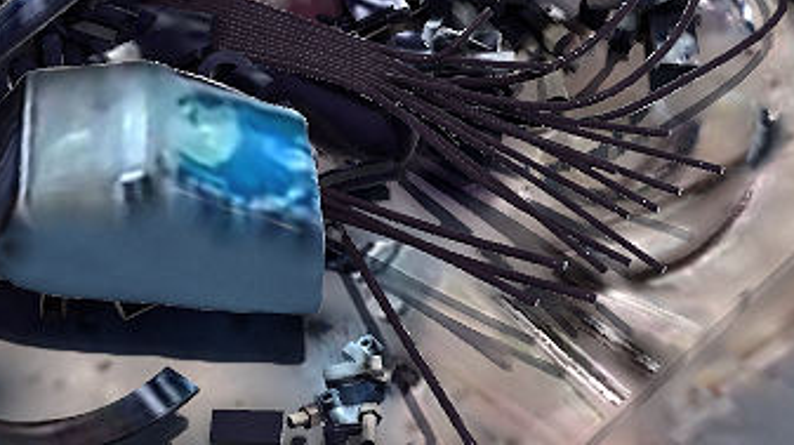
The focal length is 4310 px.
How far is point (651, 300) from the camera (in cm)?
187.4
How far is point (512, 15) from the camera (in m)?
1.95
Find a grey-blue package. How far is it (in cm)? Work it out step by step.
Pixel: (107, 142)
Opposite edges: (137, 303), (160, 63)
Size in the image = √((160 - 137)² + (303 - 63)²) = 241 px
True size ≈ 10.5 cm
Depth = focal length · true size / size in the image = 4310 · 10.5 / 241 = 187.8 cm
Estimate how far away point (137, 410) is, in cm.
179.1
